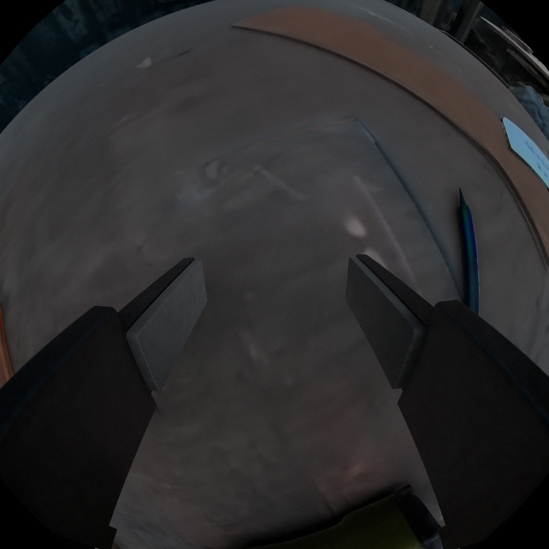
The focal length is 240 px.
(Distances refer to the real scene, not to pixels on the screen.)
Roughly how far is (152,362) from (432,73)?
411 millimetres

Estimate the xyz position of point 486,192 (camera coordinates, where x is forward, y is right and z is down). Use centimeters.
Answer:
(15.4, 20.8, -7.9)

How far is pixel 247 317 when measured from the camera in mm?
139

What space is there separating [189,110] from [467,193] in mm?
268

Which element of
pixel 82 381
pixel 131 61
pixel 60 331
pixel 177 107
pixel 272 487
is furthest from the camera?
pixel 131 61

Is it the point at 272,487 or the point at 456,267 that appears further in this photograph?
the point at 456,267

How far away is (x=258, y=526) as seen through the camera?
0.106m

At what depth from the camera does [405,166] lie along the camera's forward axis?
0.517 feet

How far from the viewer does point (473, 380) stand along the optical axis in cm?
2.4

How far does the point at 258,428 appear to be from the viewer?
12.5 centimetres

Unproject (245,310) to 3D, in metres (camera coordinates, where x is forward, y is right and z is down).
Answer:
(0.139, -0.018, 0.022)

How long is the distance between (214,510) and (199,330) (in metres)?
0.147

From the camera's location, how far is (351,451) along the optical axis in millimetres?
120

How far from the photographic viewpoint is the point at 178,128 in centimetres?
17.0

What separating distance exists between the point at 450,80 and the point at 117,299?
47.2 centimetres

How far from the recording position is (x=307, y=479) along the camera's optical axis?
11.6 cm

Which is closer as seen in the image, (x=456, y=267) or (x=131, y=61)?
(x=456, y=267)
